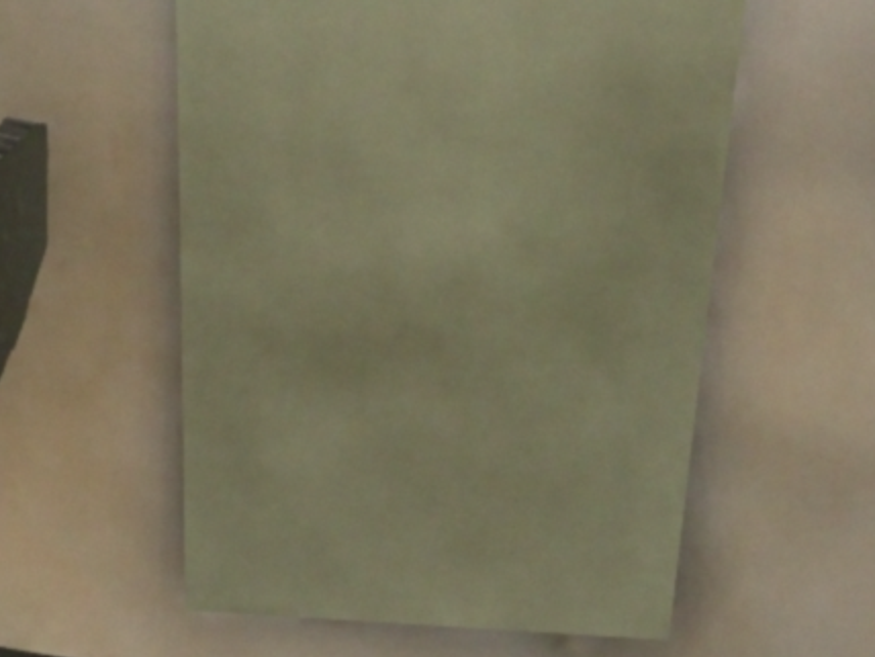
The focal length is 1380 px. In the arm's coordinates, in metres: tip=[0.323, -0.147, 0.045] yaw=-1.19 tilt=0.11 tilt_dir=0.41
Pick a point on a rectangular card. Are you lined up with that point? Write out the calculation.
Rectangular card: pixel (514, 420)
Spot straight below the gripper: (461, 83)
Offset right in the picture ≈ 0.008 m
Offset up in the picture ≈ -0.042 m
Picture right, in the arm's axes = (cos(yaw), sin(yaw)) = (cos(-1.19), sin(-1.19)) = (0.372, -0.928)
Picture up, in the arm's axes = (-sin(yaw), cos(yaw)) = (0.928, 0.372)
Move = offset right × picture right + offset up × picture up = 0.008 × (0.372, -0.928) + (-0.042) × (0.928, 0.372) = (-0.036, -0.023) m
Target = tip + move = (0.323, -0.147) + (-0.036, -0.023) = (0.287, -0.170) m
Length of the move = √((-0.036)² + (-0.023)²) = 0.043 m
Lined up (within 0.02 m)? 0.043 ≥ 0.02, so no
